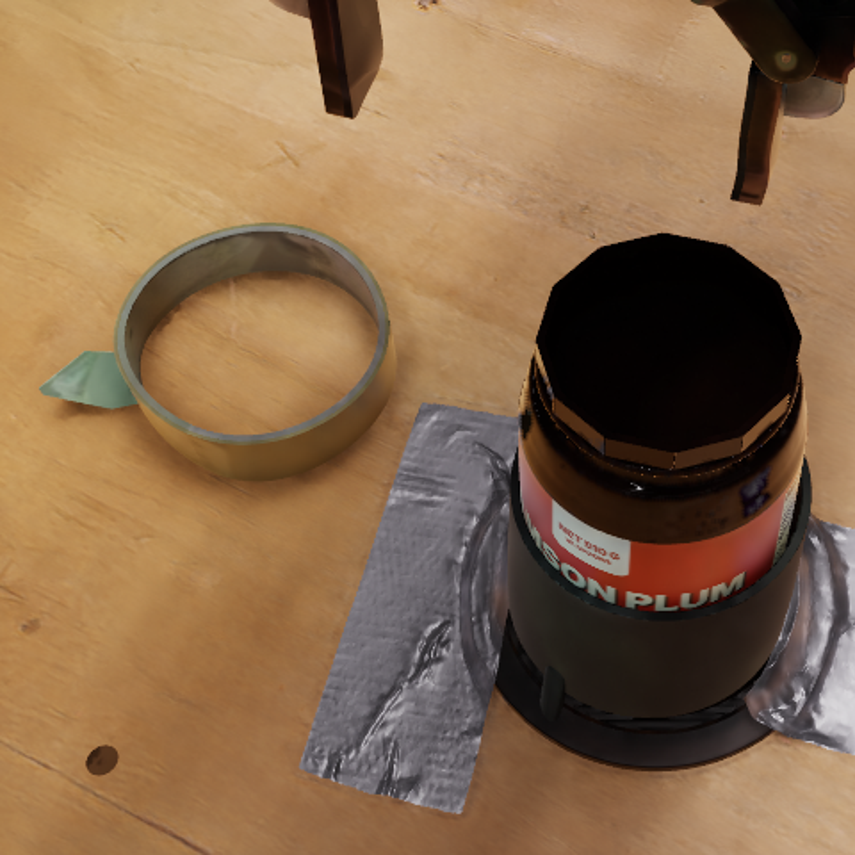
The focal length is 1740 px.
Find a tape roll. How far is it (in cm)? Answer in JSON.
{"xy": [282, 250], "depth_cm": 55.9}
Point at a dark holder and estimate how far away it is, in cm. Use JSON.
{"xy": [588, 645], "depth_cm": 45.4}
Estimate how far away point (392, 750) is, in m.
0.49
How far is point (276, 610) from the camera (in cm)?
51.0
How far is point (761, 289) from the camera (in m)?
0.41
